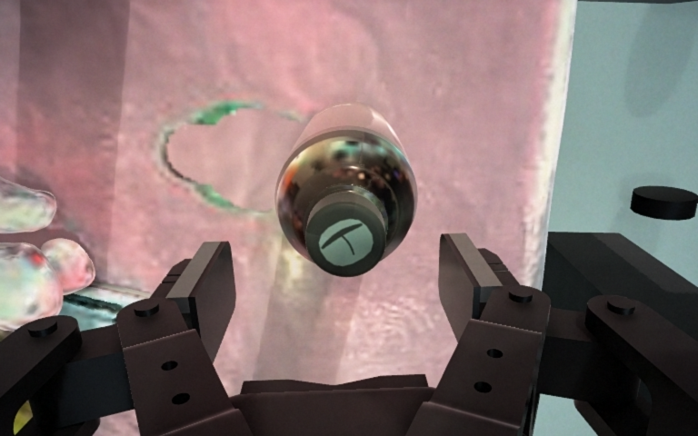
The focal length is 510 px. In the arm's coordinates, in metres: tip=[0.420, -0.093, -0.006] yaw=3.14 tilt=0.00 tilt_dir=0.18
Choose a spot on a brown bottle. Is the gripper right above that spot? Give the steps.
Brown bottle: pixel (369, 164)
Where the gripper would land: (337, 233)
Error right in the picture ~ 0.013 m
Error up in the picture ~ 0.018 m
Picture right, in the arm's axes = (cos(yaw), sin(yaw)) = (cos(3.14), sin(3.14)) = (-1.000, 0.002)
Picture up, in the arm's axes = (-sin(yaw), cos(yaw)) = (-0.002, -1.000)
Move = error right * picture right + error up * picture up = 0.013 * (-1.000, 0.002) + 0.018 * (-0.002, -1.000) = (-0.013, -0.018) m
New position = tip + move = (0.420, -0.093) + (-0.013, -0.018) = (0.407, -0.111) m
Distance to move = sqrt((-0.013)**2 + (-0.018)**2) = 0.022 m
Lined up (within 0.02 m)? 0.022 >= 0.02, so no
